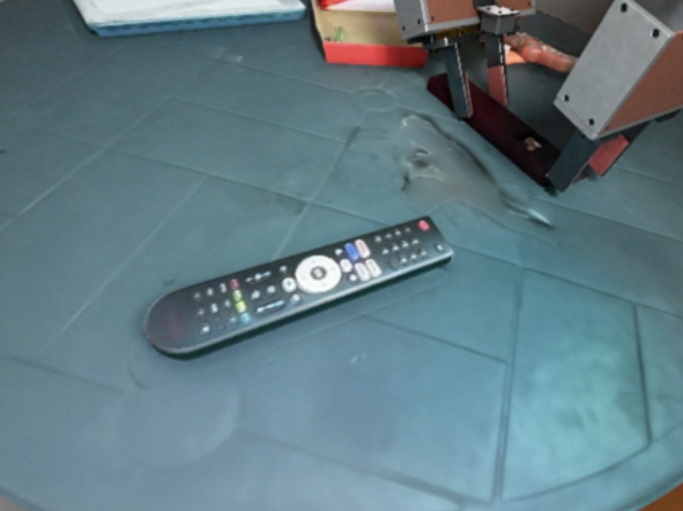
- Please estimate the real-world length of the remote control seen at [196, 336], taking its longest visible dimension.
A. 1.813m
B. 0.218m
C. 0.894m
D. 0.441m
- B.
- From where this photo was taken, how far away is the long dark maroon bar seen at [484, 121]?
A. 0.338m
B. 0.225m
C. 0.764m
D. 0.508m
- D.
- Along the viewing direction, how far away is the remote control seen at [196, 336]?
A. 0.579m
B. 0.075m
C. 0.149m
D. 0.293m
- D.
